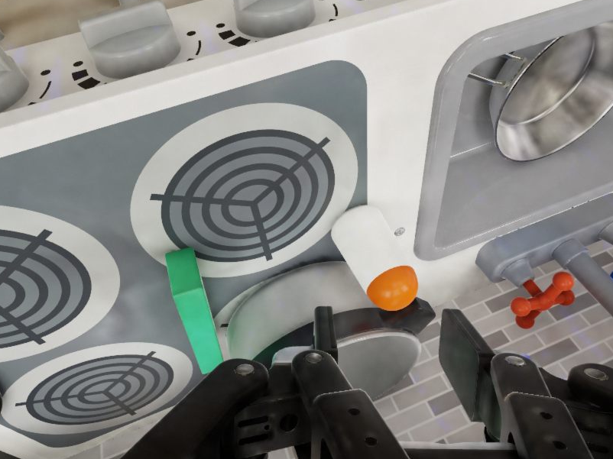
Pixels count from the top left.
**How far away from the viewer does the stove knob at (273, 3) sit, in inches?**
8.0 inches

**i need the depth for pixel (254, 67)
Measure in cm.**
17.4 centimeters

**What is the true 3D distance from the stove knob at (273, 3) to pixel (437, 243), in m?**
0.206 meters

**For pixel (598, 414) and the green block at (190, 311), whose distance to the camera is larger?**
The green block at (190, 311)

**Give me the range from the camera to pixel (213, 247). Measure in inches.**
9.6 inches

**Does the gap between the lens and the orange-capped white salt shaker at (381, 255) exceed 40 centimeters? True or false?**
False

